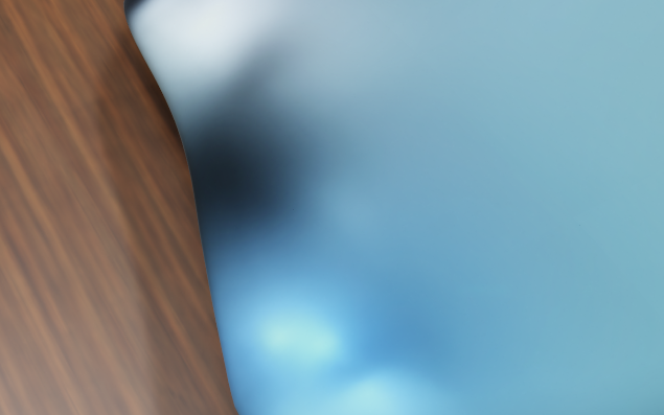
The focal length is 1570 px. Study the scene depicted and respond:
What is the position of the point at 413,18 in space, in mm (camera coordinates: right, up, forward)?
(15, 35, 291)

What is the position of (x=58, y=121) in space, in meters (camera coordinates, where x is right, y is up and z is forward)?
(-0.057, 0.018, 0.327)

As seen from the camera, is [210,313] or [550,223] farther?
[210,313]

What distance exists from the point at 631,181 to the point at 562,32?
3.2cm

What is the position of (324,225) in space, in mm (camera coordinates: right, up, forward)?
(-1, -3, 271)

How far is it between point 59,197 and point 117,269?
22 mm

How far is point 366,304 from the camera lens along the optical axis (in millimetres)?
259

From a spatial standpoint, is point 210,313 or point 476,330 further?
point 210,313

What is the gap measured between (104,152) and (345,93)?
2.48 inches

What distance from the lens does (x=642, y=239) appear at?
0.27 m

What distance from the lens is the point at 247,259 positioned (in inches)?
10.71

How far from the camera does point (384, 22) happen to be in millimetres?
292

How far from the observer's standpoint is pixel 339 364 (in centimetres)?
25.1

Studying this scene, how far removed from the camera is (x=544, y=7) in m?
0.29

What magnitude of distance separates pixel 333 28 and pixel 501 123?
3.9 cm

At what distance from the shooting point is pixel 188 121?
292 millimetres

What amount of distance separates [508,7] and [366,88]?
0.03m

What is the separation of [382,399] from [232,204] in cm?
5.3

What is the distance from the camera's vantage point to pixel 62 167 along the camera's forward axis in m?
0.32

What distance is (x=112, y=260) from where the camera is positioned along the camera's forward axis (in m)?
0.31
